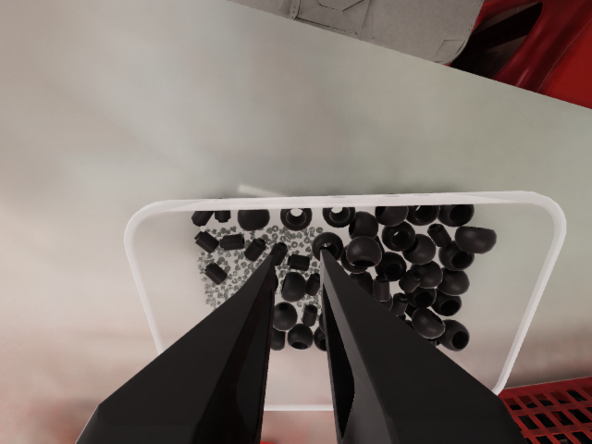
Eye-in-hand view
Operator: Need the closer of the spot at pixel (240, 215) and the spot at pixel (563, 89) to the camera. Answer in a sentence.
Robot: The spot at pixel (240, 215) is closer to the camera.
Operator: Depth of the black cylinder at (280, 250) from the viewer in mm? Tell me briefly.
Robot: About 133 mm.
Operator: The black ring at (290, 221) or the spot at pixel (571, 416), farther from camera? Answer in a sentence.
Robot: The spot at pixel (571, 416) sits farther back.
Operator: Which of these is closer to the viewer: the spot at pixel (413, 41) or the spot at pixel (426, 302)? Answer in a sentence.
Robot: The nearer one is the spot at pixel (426, 302).
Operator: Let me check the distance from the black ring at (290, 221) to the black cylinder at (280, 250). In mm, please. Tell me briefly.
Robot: About 17 mm.
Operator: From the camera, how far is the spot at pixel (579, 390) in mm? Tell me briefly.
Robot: 174 mm, roughly.
